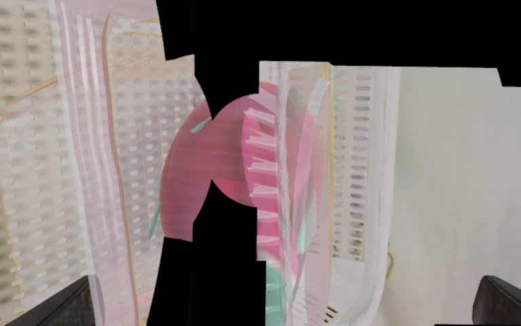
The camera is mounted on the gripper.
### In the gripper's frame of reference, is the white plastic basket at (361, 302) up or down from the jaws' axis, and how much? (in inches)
5.9 inches down

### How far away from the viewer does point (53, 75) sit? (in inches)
Approx. 8.1 inches

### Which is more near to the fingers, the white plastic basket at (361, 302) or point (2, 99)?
Point (2, 99)

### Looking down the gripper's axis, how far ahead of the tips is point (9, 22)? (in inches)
Approx. 4.4 inches

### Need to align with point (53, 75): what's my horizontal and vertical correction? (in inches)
4.1 inches to the left, 1.0 inches up

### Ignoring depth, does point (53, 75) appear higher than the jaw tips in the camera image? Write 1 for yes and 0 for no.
1

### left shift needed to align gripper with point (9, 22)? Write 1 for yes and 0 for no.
1

